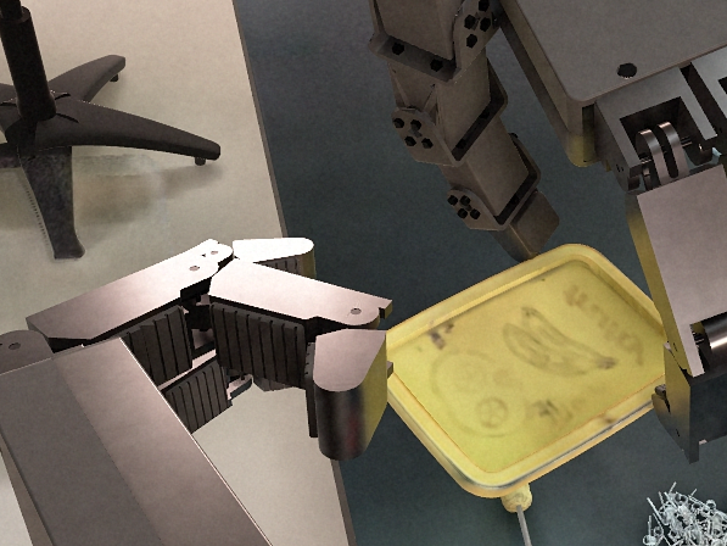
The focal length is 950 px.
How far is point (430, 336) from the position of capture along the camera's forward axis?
35.3 cm

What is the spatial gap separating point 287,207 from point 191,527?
0.364m

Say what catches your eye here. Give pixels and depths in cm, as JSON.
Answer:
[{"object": "yellow tray", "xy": [514, 340], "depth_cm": 35.5}]

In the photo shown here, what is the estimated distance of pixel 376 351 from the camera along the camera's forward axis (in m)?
0.241

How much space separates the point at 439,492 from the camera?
1.367 feet

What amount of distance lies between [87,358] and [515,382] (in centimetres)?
16.7

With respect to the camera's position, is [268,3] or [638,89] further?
[268,3]

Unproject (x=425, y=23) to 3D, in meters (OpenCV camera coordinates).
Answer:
(0.020, -0.078, 0.301)

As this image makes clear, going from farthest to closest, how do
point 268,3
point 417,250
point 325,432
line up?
point 268,3 > point 417,250 > point 325,432

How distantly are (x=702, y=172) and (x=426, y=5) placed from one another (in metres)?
0.098

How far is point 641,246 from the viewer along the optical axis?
0.877 feet

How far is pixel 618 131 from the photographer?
0.837 ft

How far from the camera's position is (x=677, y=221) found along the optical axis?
25.3 cm

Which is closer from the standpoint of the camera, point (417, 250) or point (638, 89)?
point (638, 89)

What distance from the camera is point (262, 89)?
0.601 metres

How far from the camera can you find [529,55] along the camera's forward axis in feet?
0.956

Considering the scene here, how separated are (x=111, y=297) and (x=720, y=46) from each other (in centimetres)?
18.0

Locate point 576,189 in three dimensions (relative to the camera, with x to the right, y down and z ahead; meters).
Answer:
(0.126, -0.049, 0.557)
